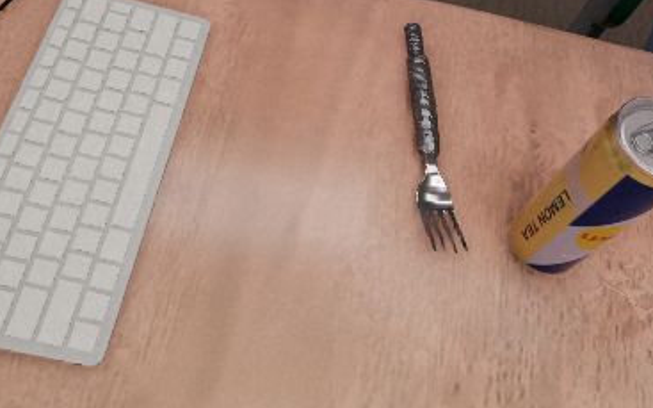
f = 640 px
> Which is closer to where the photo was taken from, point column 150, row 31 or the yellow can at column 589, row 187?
The yellow can at column 589, row 187, by the look of it.
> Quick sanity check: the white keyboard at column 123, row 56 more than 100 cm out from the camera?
no
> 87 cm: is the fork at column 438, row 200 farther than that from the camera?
no
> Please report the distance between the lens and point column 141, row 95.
46.3 cm.
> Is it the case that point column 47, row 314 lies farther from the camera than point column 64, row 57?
no
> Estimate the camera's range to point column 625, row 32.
Its depth is about 161.5 cm.
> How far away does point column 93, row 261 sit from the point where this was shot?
Approximately 40.5 cm.
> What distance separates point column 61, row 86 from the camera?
It's roughly 45.2 cm from the lens.
